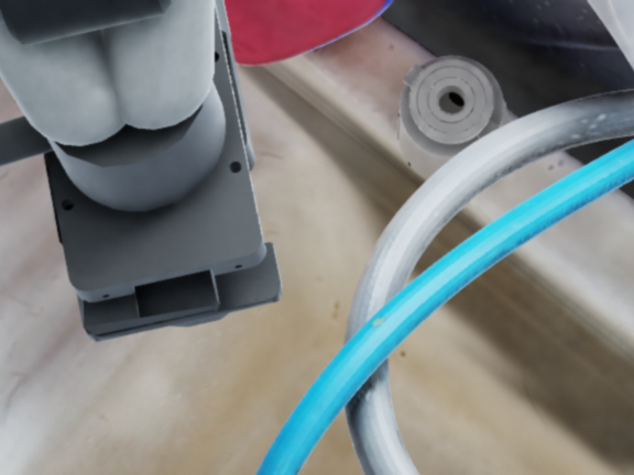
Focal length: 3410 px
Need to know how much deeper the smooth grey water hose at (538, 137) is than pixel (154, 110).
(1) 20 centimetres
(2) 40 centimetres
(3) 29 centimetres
(1) 20 centimetres
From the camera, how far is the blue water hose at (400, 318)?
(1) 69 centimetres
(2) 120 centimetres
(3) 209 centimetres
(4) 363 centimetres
(2) 120 centimetres
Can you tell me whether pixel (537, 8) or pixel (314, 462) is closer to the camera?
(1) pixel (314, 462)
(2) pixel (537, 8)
(2) pixel (537, 8)
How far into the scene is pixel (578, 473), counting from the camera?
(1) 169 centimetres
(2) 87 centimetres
(1) 169 centimetres
